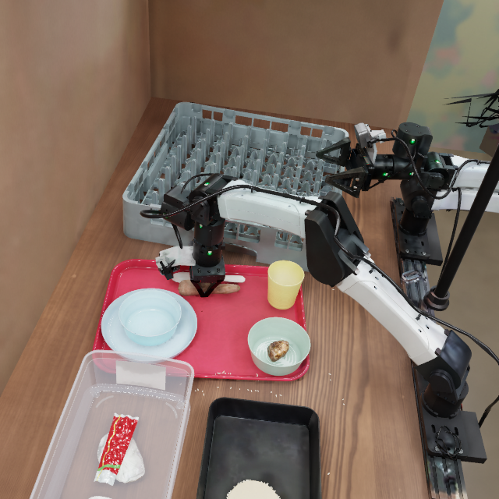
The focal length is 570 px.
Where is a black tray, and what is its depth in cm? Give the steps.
Location: (294, 459)
Edge pixels: (203, 447), (320, 447)
Apparent size = 320 − 203 = 117 px
True size ≈ 19.2 cm
Depth = focal length × true size / apparent size = 570 × 19.2 / 117 = 93.5 cm
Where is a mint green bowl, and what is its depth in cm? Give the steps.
Location: (267, 333)
Edge pixels: (248, 346), (310, 346)
Apparent size = 310 − 248 = 62 px
True size ≈ 11.6 cm
Depth = focal length × true size / apparent size = 570 × 11.6 / 62 = 106.6 cm
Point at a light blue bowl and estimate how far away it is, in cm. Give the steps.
Location: (139, 320)
Edge pixels: (124, 329), (178, 303)
Apparent size = √((178 − 124)² + (329 − 303)²) = 60 px
True size ≈ 12.1 cm
Depth = focal length × true size / apparent size = 570 × 12.1 / 60 = 115.0 cm
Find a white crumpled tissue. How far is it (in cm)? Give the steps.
Location: (127, 472)
Edge pixels: (123, 458), (144, 466)
Apparent size = √((144 − 123)² + (466 − 458)²) = 22 px
True size ≈ 3.6 cm
Depth = focal length × true size / apparent size = 570 × 3.6 / 22 = 93.3 cm
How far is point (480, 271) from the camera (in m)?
2.529
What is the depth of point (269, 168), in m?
1.565
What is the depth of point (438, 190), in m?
1.301
